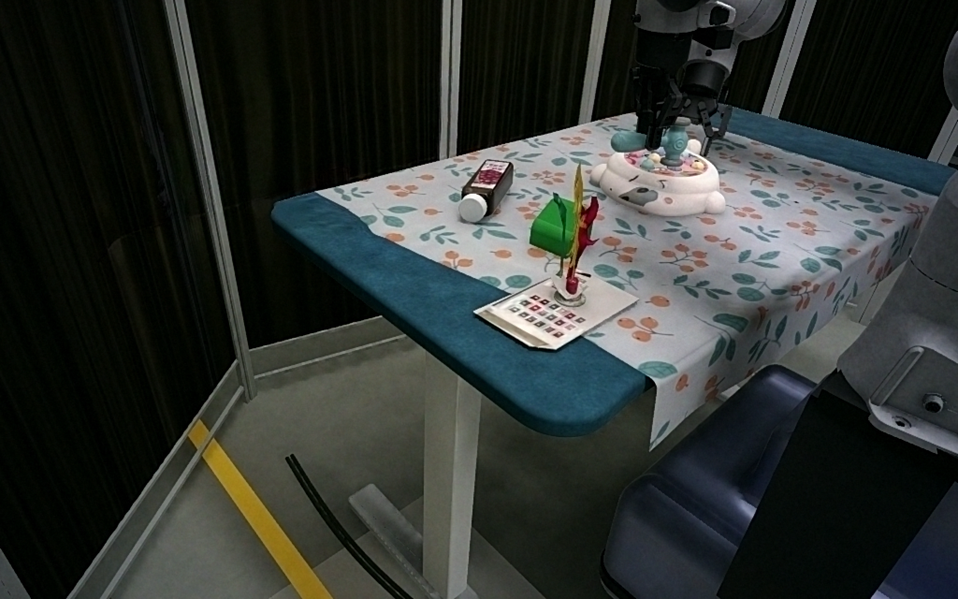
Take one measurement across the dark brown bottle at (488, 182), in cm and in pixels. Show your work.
Real size ≈ 6.1 cm
Opposite edges: (475, 172), (504, 195)
Size in pixels = √((504 - 475)² + (195 - 172)²) = 37 px
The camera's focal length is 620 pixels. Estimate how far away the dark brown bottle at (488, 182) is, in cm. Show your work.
Depth = focal length · real size / size in pixels = 620 · 6.1 / 37 = 102.2 cm
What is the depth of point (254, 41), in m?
1.238
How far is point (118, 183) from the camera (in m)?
1.043
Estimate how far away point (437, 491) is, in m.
1.048
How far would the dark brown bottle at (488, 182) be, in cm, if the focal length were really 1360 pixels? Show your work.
Depth = focal length · real size / size in pixels = 1360 · 6.1 / 37 = 224.2 cm
